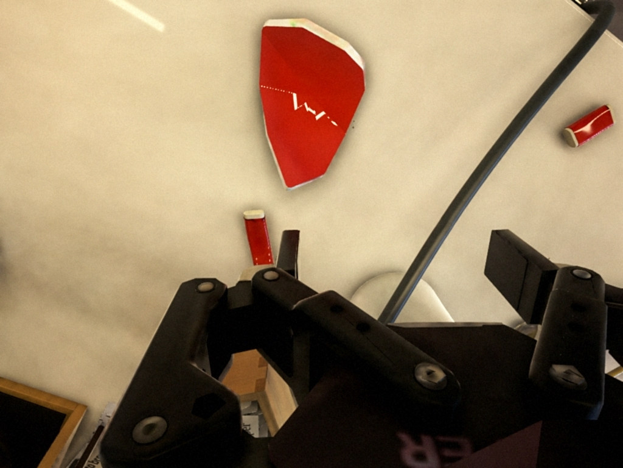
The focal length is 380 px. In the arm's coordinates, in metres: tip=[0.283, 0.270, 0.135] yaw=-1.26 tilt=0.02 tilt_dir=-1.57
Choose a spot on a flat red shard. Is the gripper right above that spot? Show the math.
Flat red shard: pixel (327, 85)
Where the gripper would land: (352, 175)
Error right in the image ~ -0.019 m
Error up in the image ~ 0.061 m
Image right, in the arm's axes = (cos(yaw), sin(yaw)) = (cos(-1.26), sin(-1.26)) = (0.306, -0.952)
Image up, in the arm's axes = (-sin(yaw), cos(yaw)) = (0.952, 0.306)
Move = error right * image right + error up * image up = -0.019 * (0.306, -0.952) + 0.061 * (0.952, 0.306) = (0.052, 0.037) m
Goal = tip + move = (0.283, 0.270) + (0.052, 0.037) = (0.335, 0.307) m
Length of the move = sqrt(0.052**2 + 0.037**2) = 0.064 m
Lined up (within 0.02 m)? 0.064 >= 0.02, so no
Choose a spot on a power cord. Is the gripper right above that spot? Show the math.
Power cord: pixel (404, 293)
Where the gripper would land: (352, 175)
Error right in the image ~ 0.017 m
Error up in the image ~ -0.040 m
Image right, in the arm's axes = (cos(yaw), sin(yaw)) = (cos(-1.26), sin(-1.26)) = (0.306, -0.952)
Image up, in the arm's axes = (-sin(yaw), cos(yaw)) = (0.952, 0.306)
Move = error right * image right + error up * image up = 0.017 * (0.306, -0.952) + (-0.040) * (0.952, 0.306) = (-0.033, -0.028) m
Goal = tip + move = (0.283, 0.270) + (-0.033, -0.028) = (0.250, 0.242) m
Length of the move = sqrt((-0.033)**2 + (-0.028)**2) = 0.043 m
Lined up (within 0.02 m)? 0.043 >= 0.02, so no
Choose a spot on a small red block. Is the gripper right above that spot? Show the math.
Small red block: pixel (607, 118)
Where the gripper would land: (352, 175)
Error right in the image ~ 0.172 m
Error up in the image ~ 0.038 m
Image right, in the arm's axes = (cos(yaw), sin(yaw)) = (cos(-1.26), sin(-1.26)) = (0.306, -0.952)
Image up, in the arm's axes = (-sin(yaw), cos(yaw)) = (0.952, 0.306)
Move = error right * image right + error up * image up = 0.172 * (0.306, -0.952) + 0.038 * (0.952, 0.306) = (0.089, -0.152) m
Goal = tip + move = (0.283, 0.270) + (0.089, -0.152) = (0.372, 0.118) m
Length of the move = sqrt(0.089**2 + (-0.152)**2) = 0.176 m
Lined up (within 0.02 m)? 0.176 >= 0.02, so no
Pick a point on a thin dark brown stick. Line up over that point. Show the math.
Thin dark brown stick: pixel (86, 456)
Where the gripper would land: (352, 175)
Error right in the image ~ -0.227 m
Error up in the image ~ -0.234 m
Image right, in the arm's axes = (cos(yaw), sin(yaw)) = (cos(-1.26), sin(-1.26)) = (0.306, -0.952)
Image up, in the arm's axes = (-sin(yaw), cos(yaw)) = (0.952, 0.306)
Move = error right * image right + error up * image up = -0.227 * (0.306, -0.952) + (-0.234) * (0.952, 0.306) = (-0.292, 0.144) m
Goal = tip + move = (0.283, 0.270) + (-0.292, 0.144) = (-0.009, 0.414) m
Length of the move = sqrt((-0.292)**2 + 0.144**2) = 0.326 m
Lined up before moving (within 0.02 m)? 0.326 >= 0.02, so no
